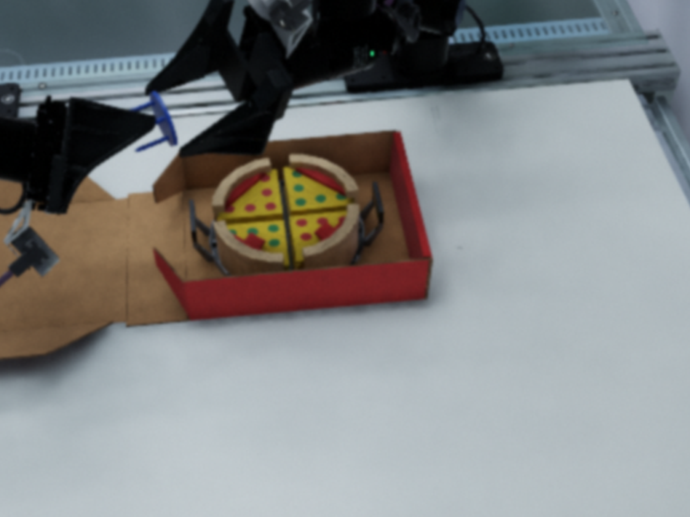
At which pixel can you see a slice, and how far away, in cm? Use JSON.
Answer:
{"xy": [233, 198], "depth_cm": 106.2}

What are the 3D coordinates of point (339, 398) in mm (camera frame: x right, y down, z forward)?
(-5, 134, 948)

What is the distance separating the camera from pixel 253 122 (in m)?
0.909

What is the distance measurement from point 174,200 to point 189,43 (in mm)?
255

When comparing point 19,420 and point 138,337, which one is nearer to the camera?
point 19,420

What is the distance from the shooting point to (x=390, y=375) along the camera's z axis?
0.966 meters

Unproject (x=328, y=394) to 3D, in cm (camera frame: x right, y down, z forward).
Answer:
(-1.6, 13.2, 95.0)

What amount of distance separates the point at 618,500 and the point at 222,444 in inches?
14.10

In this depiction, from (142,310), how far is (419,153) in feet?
1.261

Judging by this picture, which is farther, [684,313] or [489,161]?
[489,161]

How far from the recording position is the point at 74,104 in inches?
33.69

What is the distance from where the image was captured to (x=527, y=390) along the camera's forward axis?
958 millimetres

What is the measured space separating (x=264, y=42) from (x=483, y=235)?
1.171ft

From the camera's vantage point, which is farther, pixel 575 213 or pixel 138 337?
pixel 575 213

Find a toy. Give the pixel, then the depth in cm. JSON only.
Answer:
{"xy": [341, 252], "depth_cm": 102.4}

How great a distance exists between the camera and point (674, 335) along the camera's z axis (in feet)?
3.298

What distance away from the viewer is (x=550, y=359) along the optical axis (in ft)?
3.224

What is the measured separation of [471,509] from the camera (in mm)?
870

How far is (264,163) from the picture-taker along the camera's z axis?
108.7 centimetres
